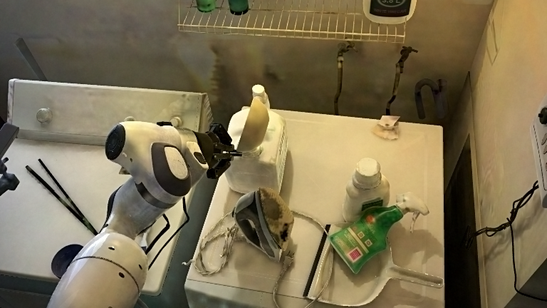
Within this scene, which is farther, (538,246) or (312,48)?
(312,48)

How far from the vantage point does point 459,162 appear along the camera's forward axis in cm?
176.7

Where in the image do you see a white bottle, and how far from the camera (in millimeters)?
[361, 204], 1309 millimeters

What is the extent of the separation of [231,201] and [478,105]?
2.802ft

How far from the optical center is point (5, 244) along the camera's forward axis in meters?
1.53

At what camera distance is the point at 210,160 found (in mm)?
1073

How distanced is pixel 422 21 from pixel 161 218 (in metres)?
1.07

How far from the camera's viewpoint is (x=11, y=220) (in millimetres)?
1586

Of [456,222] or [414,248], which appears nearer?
[414,248]

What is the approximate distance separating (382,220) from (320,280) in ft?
0.75

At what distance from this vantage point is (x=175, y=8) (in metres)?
1.76

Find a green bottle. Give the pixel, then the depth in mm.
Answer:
[379,222], 1297 mm

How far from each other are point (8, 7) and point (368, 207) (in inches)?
60.98

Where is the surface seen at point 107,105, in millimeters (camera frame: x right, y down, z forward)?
(-573, -166, 1709)

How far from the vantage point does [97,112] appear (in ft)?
5.63

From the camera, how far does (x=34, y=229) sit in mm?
1559

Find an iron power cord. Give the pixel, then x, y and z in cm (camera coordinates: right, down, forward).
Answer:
(288, 260), at (4.1, 28.7, 133.1)

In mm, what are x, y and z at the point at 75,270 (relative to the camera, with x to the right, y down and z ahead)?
(-271, 159, 676)

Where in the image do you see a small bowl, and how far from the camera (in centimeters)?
[253,120], 112.4 centimeters

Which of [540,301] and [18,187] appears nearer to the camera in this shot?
[540,301]

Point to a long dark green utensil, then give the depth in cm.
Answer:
(86,221), 155.3 cm

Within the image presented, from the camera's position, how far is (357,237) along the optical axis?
1295mm
